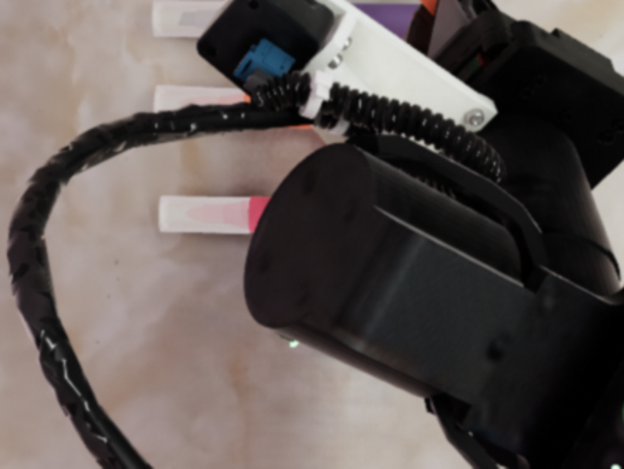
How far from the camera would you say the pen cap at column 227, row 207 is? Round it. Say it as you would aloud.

Eighty-two centimetres.

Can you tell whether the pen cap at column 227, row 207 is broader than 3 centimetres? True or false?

False.

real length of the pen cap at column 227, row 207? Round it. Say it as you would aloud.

Four centimetres.

